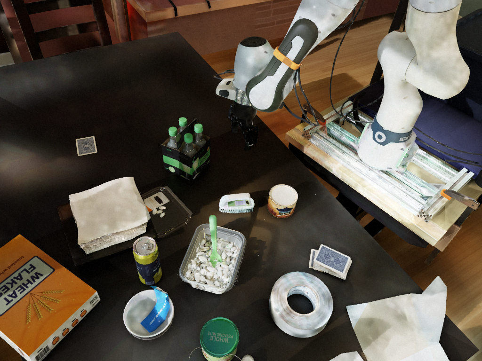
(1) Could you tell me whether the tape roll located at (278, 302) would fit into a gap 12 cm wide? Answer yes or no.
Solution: No
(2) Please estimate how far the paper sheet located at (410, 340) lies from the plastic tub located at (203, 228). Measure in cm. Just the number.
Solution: 59
